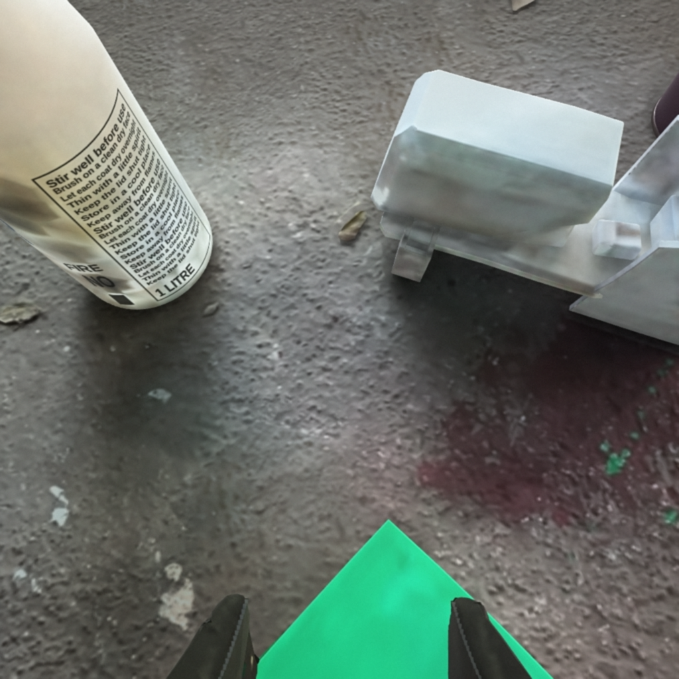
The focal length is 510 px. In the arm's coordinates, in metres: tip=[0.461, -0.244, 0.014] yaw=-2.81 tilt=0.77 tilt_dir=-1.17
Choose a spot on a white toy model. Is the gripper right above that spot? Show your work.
White toy model: at (460, 170)
Going straight down, the gripper lands at: (363, 580)
Gap right in the picture ≈ 0.052 m
Gap up in the picture ≈ 0.201 m
Picture right, in the arm's axes = (cos(yaw), sin(yaw)) = (cos(-2.81), sin(-2.81)) = (-0.946, -0.326)
Picture up, in the arm's axes = (-sin(yaw), cos(yaw)) = (0.326, -0.946)
Move = gap right × picture right + gap up × picture up = 0.052 × (-0.946, -0.326) + 0.201 × (0.326, -0.946) = (0.016, -0.207) m
Target = tip + move = (0.461, -0.244) + (0.016, -0.207) = (0.477, -0.451) m
Length of the move = √(0.016² + (-0.207)²) = 0.208 m
Lined up (within 0.02 m)? 0.208 ≥ 0.02, so no
